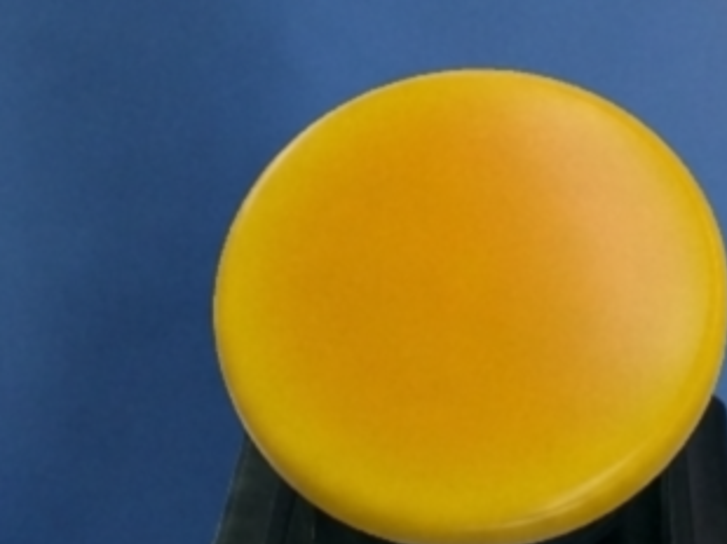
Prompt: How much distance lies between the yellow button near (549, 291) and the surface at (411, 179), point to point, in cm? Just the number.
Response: 1.4

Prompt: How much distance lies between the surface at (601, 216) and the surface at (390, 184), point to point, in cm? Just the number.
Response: 1.6

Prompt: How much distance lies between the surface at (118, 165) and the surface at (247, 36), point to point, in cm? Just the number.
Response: 2.7

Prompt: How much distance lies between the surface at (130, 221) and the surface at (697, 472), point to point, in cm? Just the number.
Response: 13.1

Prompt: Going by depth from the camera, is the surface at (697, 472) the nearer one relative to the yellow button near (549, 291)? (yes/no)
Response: no

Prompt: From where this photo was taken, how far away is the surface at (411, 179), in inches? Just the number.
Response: 5.6

